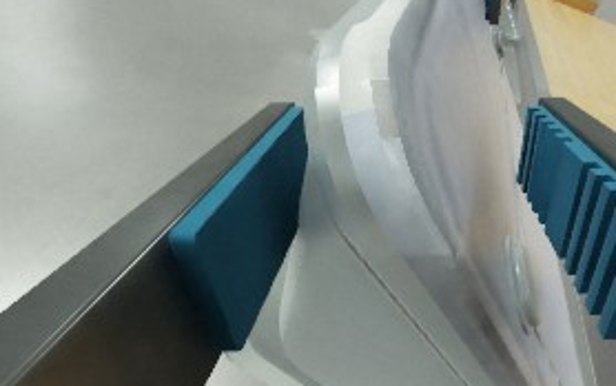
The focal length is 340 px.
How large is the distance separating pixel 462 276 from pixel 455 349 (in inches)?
0.88

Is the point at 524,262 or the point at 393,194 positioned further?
the point at 524,262

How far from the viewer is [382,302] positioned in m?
0.069

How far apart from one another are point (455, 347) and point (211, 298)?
47mm

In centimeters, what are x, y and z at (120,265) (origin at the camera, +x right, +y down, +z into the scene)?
(-1.6, 0.7, 4.0)

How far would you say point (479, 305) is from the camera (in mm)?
55

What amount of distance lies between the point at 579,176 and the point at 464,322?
0.108 ft

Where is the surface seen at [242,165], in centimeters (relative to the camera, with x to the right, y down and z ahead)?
(-0.8, -0.5, 5.7)

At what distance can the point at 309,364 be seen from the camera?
12.4cm

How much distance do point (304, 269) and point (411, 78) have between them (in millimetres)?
47

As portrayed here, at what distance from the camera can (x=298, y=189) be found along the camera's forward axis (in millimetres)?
76

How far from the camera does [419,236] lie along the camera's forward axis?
46 mm

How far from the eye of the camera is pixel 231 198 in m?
0.051

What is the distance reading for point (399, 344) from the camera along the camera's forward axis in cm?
8.1

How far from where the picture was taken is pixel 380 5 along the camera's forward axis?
57 mm

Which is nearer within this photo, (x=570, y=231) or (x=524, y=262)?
(x=570, y=231)

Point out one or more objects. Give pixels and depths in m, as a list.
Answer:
- grey rectangular container (422, 138): 0.046 m
